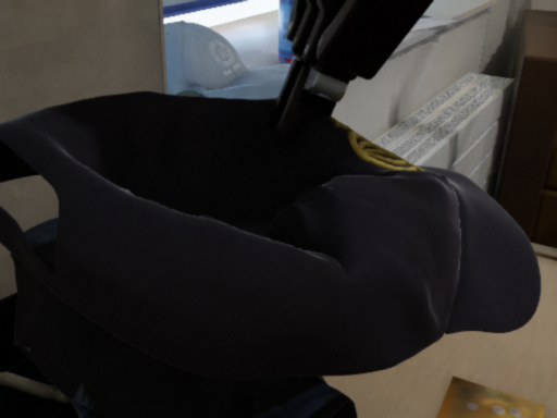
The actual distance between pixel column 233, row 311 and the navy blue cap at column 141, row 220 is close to 4.5 cm.
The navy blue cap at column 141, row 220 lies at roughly 21.3 cm from the camera.
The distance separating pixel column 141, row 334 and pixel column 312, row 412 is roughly 11.3 cm.
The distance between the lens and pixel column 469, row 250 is 28.9 cm.
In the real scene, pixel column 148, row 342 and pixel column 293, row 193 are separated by 12.2 cm, point to point.
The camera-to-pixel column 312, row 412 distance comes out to 29.0 cm.
